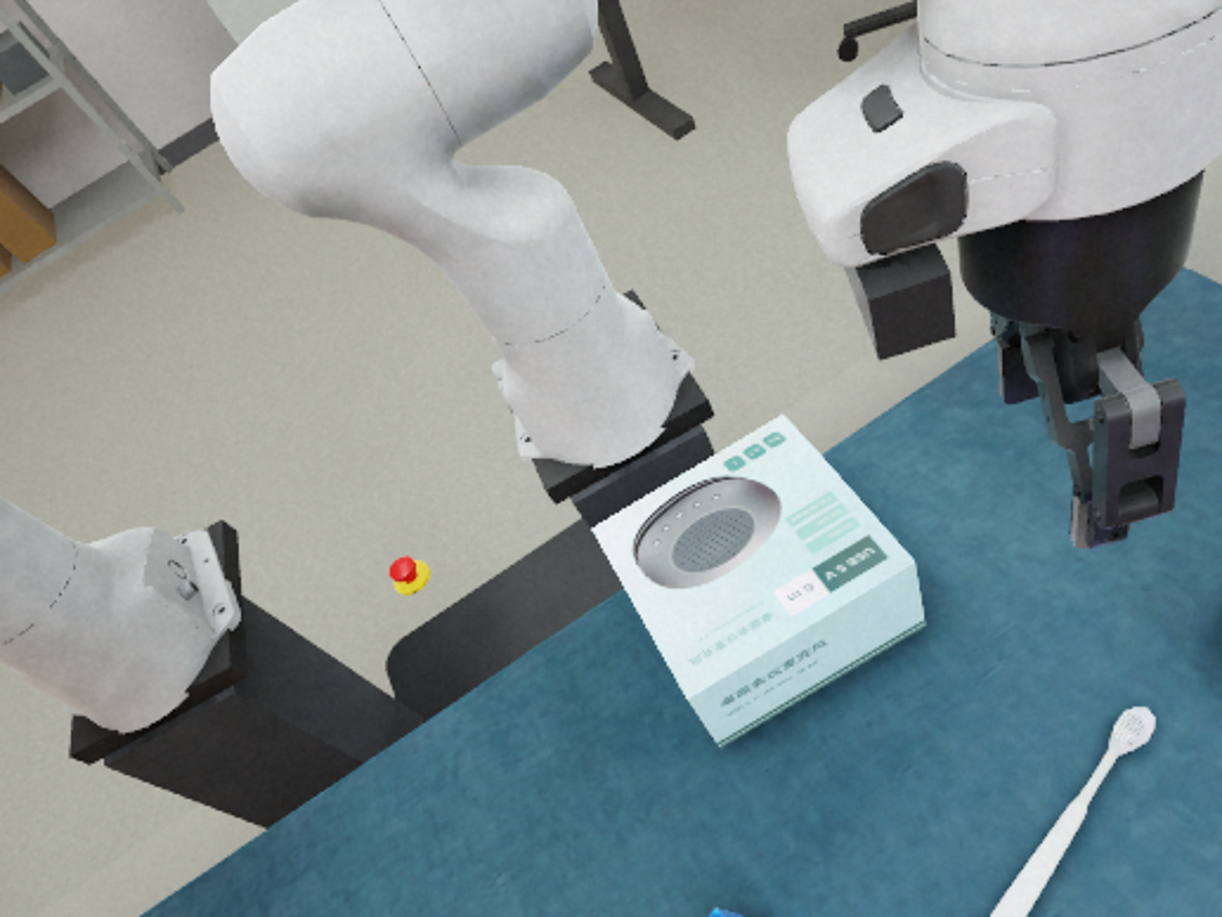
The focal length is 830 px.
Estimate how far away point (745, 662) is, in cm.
52.0
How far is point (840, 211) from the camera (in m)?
0.242
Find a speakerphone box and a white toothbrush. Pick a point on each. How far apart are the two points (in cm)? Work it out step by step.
Speakerphone box: at (724, 610), depth ≈ 54.6 cm
White toothbrush: at (1126, 731), depth ≈ 50.1 cm
Difference in the image plane ≈ 25.0 cm
Depth difference = 54.6 - 50.1 = 4.5 cm
Straight-line distance = √(difference in the image plane² + depth difference²) = √(25.0² + 4.5²) = 25.4 cm
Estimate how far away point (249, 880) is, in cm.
65.3
